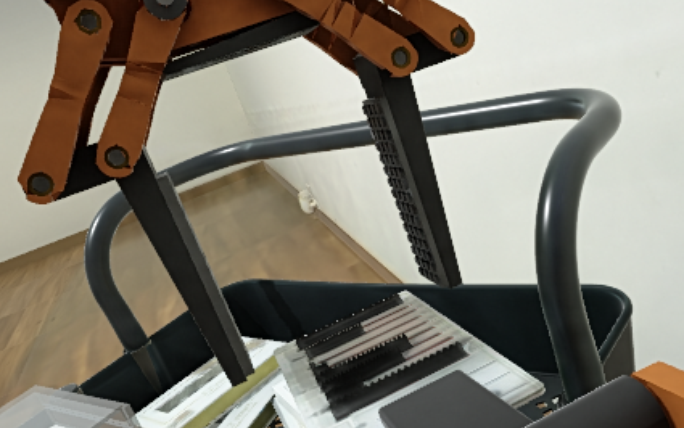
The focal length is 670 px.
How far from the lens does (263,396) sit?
1.661 feet

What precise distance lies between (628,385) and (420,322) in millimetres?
129

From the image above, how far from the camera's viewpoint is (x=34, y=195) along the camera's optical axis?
0.582 ft

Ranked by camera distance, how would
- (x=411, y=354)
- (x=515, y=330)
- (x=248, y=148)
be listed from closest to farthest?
(x=411, y=354) < (x=515, y=330) < (x=248, y=148)

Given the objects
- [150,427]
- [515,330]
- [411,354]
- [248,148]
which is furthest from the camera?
[248,148]

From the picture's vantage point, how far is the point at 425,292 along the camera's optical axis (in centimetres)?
46.7

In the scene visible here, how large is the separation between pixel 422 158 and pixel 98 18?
0.093m

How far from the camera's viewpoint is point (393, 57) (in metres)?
0.194

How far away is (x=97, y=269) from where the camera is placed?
520mm

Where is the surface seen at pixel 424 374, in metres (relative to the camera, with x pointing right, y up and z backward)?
(0.021, -0.042, -0.171)

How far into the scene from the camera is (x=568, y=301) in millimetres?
272

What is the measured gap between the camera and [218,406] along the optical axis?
500mm

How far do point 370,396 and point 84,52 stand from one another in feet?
0.366

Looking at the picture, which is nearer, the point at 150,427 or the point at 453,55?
the point at 453,55

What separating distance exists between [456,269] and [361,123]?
0.284 meters

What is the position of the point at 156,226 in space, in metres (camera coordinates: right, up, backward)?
(-0.050, -0.004, -0.189)

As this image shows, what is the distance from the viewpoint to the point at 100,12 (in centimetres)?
17.7

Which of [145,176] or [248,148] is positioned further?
[248,148]

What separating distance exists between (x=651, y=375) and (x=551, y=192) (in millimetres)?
209

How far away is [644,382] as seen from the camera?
7.7 centimetres

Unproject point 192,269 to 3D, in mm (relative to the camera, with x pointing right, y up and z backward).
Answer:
(-41, -16, -193)

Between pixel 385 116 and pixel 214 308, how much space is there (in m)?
0.075
